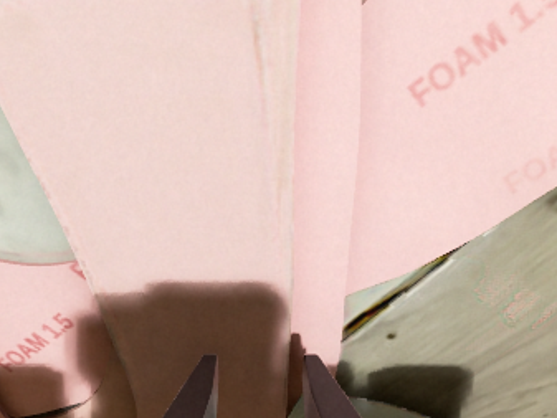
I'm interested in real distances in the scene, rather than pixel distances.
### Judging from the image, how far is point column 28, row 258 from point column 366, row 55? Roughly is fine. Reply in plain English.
The vector from point column 28, row 258 to point column 366, row 55 has a length of 12 centimeters.

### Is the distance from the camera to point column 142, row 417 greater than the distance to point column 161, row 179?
yes

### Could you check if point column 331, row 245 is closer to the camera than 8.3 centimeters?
no

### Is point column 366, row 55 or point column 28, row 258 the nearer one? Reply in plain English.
Comparing point column 366, row 55 with point column 28, row 258, the nearer to the camera is point column 366, row 55.

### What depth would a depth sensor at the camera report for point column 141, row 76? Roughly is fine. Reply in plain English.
The distance from the camera to point column 141, row 76 comes out to 10 centimeters.

